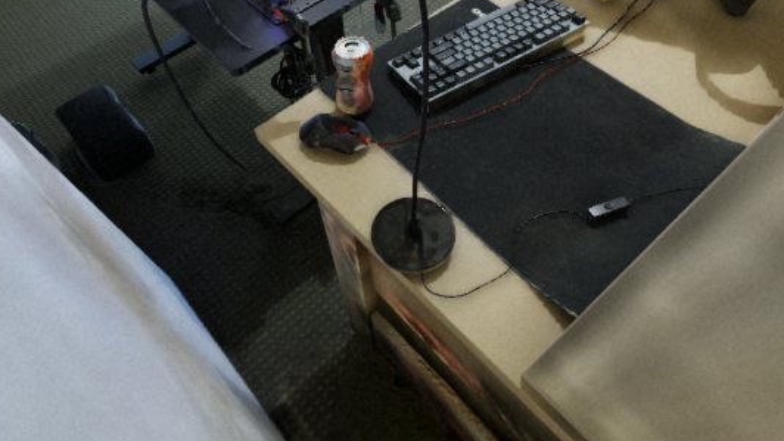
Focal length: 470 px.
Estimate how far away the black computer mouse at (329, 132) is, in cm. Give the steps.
Actual size ≈ 12.1 cm
Edges: (300, 128), (371, 139)
Apparent size = sqrt((371 - 300)^2 + (139 - 128)^2) = 72 px
Depth = focal length * actual size / apparent size = 470 * 12.1 / 72 = 79.0 cm
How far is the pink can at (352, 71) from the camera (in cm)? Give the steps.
Actual size ≈ 12.6 cm
Edges: (351, 35), (354, 114)
Apparent size = sqrt((354 - 351)^2 + (114 - 35)^2) = 79 px
Depth = focal length * actual size / apparent size = 470 * 12.6 / 79 = 75.0 cm
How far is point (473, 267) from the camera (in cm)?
66.1
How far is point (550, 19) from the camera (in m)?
0.865
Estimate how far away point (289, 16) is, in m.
0.968
